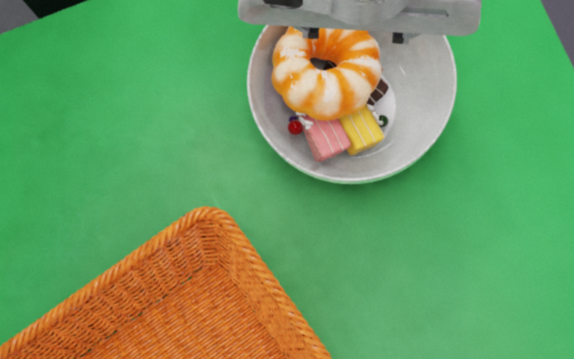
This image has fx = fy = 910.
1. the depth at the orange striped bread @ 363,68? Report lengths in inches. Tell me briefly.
The range from the camera to the orange striped bread @ 363,68 is 34.7 inches.
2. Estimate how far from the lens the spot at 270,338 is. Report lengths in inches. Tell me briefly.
Looking through the camera, the spot at 270,338 is about 35.7 inches away.
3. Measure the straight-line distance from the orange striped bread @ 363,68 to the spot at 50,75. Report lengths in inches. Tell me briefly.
Going straight from the orange striped bread @ 363,68 to the spot at 50,75 covers 13.9 inches.
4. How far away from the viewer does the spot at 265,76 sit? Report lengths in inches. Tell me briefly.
The spot at 265,76 lies at roughly 36.3 inches from the camera.
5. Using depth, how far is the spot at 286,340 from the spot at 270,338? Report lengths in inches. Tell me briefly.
The real-world distance between the spot at 286,340 and the spot at 270,338 is approximately 1.3 inches.
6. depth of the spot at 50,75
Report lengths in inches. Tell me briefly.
In camera coordinates, the spot at 50,75 has a depth of 39.3 inches.
